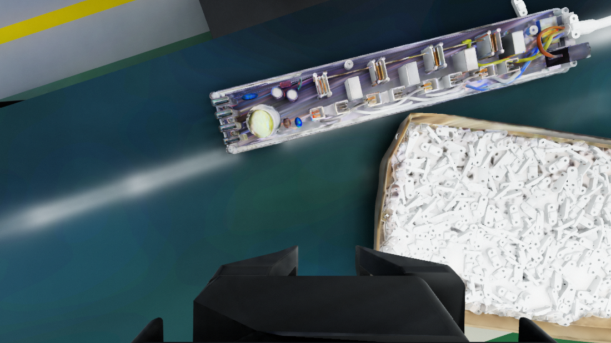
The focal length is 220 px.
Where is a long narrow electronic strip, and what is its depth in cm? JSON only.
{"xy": [289, 99], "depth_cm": 19.2}
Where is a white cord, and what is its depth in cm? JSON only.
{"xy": [587, 24], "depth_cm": 20.0}
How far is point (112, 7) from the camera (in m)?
0.898
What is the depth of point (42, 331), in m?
0.238
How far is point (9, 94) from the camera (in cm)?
91.6
